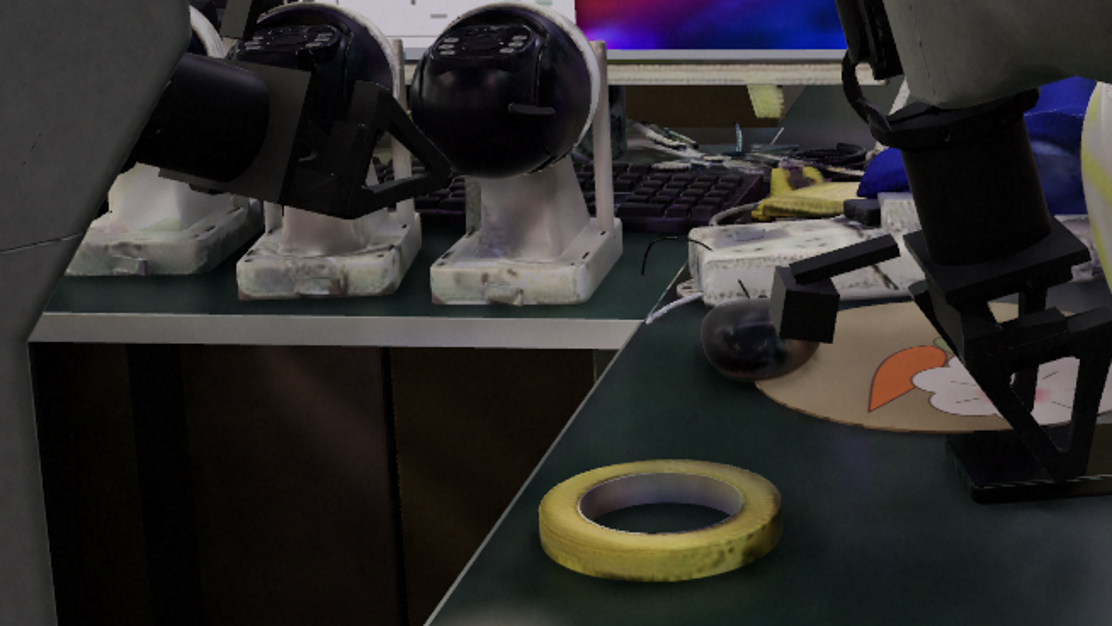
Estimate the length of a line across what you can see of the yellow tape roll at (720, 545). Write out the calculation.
Real size ≈ 10.3 cm
Edges: (539, 520), (781, 520)
Apparent size = 781 - 539 = 242 px
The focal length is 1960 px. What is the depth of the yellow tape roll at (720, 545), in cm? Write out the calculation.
Depth = focal length · real size / apparent size = 1960 · 10.3 / 242 = 83.4 cm
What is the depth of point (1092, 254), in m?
1.23
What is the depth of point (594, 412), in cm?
101.5
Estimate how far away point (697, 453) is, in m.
0.95
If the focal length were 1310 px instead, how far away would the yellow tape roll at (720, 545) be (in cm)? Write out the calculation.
Depth = focal length · real size / apparent size = 1310 · 10.3 / 242 = 55.8 cm
